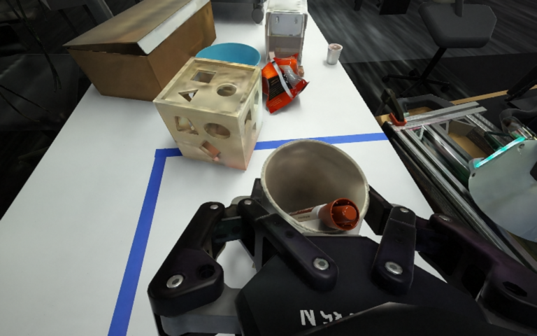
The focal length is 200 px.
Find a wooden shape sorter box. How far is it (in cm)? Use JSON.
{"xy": [215, 129], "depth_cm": 46.9}
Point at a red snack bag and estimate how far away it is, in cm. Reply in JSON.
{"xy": [285, 71], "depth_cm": 49.4}
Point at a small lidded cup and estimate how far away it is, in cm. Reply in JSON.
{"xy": [334, 48], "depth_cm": 61.6}
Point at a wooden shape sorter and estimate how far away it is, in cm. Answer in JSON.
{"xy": [203, 97], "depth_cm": 32.6}
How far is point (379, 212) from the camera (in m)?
0.128
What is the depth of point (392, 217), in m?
0.108
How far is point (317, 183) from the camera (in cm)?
19.9
